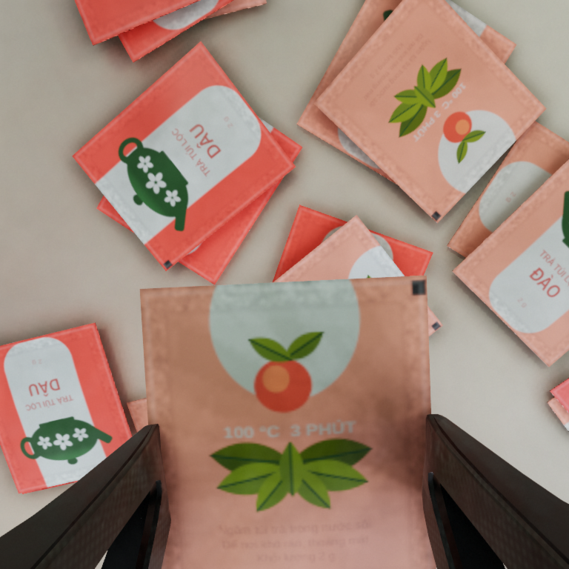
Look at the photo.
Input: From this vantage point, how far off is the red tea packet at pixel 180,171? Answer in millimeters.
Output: 182 millimetres.
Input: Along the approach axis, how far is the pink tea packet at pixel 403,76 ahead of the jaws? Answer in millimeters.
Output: 121 millimetres.
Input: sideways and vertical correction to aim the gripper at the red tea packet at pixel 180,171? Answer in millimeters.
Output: 45 millimetres left / 42 millimetres up.
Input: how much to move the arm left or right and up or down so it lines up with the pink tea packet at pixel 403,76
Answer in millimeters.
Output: 49 millimetres right / 80 millimetres up.
